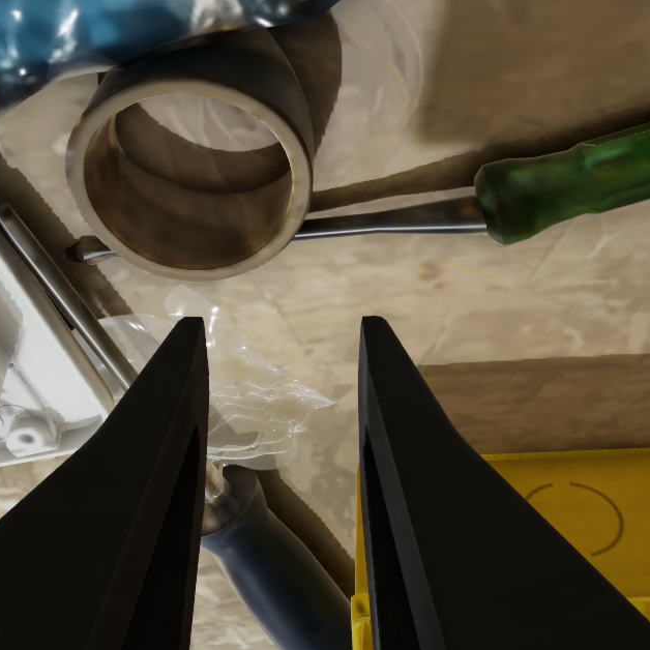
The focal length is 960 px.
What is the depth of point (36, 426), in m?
0.226
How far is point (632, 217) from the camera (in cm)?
19.8
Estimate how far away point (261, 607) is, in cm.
26.0
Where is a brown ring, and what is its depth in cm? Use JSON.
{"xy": [229, 244], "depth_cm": 18.5}
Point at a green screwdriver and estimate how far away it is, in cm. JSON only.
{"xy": [514, 197], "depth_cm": 17.8}
